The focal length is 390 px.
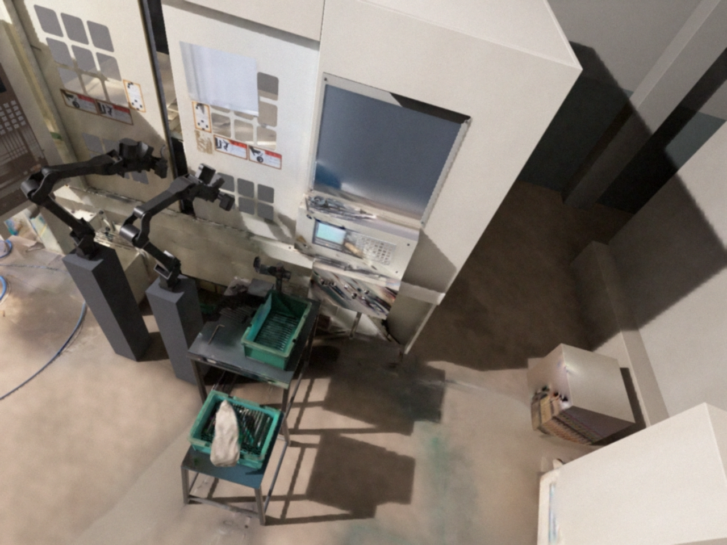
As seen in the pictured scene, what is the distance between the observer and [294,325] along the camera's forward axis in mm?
1818

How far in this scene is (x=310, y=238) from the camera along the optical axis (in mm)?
1734

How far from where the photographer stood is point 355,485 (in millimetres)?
2077

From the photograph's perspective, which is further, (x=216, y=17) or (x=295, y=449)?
(x=295, y=449)

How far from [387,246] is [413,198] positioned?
235 millimetres

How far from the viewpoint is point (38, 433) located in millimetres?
1931

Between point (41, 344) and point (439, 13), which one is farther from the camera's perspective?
point (41, 344)

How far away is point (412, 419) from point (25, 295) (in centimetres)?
250.6

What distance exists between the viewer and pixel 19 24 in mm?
1384

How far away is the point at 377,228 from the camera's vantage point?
1.630 m

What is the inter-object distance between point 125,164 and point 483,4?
1.478 m

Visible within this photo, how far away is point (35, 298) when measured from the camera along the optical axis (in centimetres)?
237.4

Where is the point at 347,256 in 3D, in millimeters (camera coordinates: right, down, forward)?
(-75, -75, 1773)

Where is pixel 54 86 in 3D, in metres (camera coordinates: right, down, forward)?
(-1.248, -0.752, 1.556)

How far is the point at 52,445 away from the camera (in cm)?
191.1

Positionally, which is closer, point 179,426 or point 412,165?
point 412,165

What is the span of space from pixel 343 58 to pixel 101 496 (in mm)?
2186
